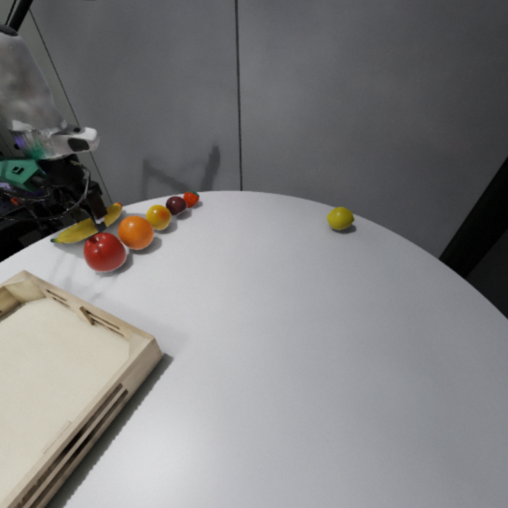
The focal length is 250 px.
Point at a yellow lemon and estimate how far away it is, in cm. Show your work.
Pixel: (336, 217)
Endpoints: (331, 210), (348, 226)
Apparent size = √((348 − 331)² + (226 − 210)²) = 23 px
True size ≈ 5.5 cm
Distance from the camera = focal length × true size ÷ apparent size = 250 × 5.5 ÷ 23 = 59.8 cm
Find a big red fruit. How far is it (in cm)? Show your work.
Pixel: (112, 257)
Endpoints: (89, 267), (118, 238)
Apparent size = √((118 − 89)² + (267 − 238)²) = 41 px
True size ≈ 7.6 cm
Distance from the camera = focal length × true size ÷ apparent size = 250 × 7.6 ÷ 41 = 46.3 cm
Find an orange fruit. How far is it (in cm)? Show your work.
Pixel: (136, 228)
Endpoints: (136, 216), (136, 249)
Apparent size = 249 − 216 = 33 px
True size ≈ 7.0 cm
Distance from the camera = focal length × true size ÷ apparent size = 250 × 7.0 ÷ 33 = 53.0 cm
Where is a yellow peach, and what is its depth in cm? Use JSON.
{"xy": [157, 220], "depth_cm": 57.8}
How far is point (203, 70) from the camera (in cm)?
107.8
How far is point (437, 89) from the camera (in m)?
0.785
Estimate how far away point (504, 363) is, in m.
0.366
